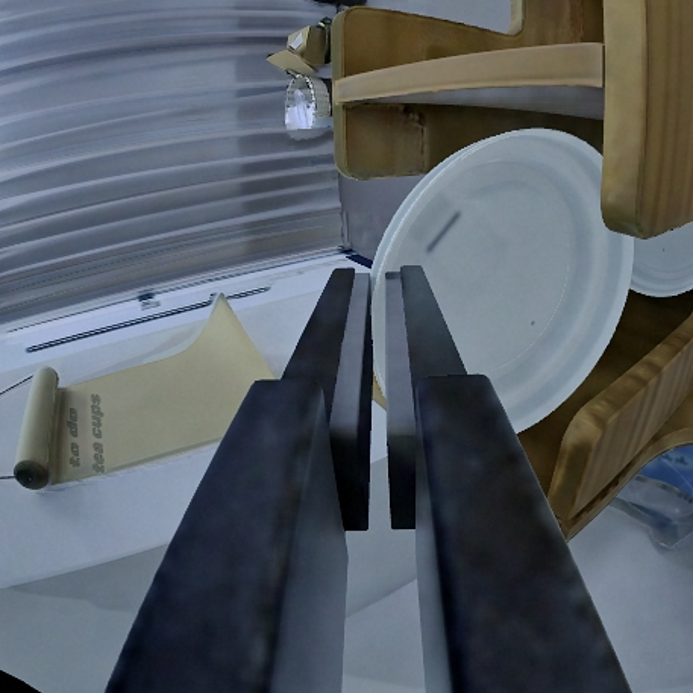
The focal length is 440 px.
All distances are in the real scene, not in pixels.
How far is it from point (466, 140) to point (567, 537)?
15.2 centimetres

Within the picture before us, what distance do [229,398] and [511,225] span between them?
2.144 ft

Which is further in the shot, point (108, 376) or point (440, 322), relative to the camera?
point (108, 376)

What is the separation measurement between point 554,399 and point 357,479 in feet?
0.309

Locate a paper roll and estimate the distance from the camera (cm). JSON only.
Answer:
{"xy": [75, 425], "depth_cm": 66.6}

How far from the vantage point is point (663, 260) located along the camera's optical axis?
8.05 inches

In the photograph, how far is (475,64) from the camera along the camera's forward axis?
7.8 centimetres

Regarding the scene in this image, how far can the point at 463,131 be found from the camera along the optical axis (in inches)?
6.33

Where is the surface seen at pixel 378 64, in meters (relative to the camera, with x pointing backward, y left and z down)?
(-0.132, -0.009, -0.098)

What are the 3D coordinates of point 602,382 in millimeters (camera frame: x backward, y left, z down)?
(-150, -98, 17)

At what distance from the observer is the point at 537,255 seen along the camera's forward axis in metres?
0.108

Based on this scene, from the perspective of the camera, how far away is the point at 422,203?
0.283 ft

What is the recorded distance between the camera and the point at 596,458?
91mm

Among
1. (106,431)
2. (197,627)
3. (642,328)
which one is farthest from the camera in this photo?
(106,431)

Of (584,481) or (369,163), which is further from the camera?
(369,163)

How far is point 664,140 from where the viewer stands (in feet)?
0.191

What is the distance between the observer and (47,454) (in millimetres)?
552

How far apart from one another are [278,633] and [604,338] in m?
0.126
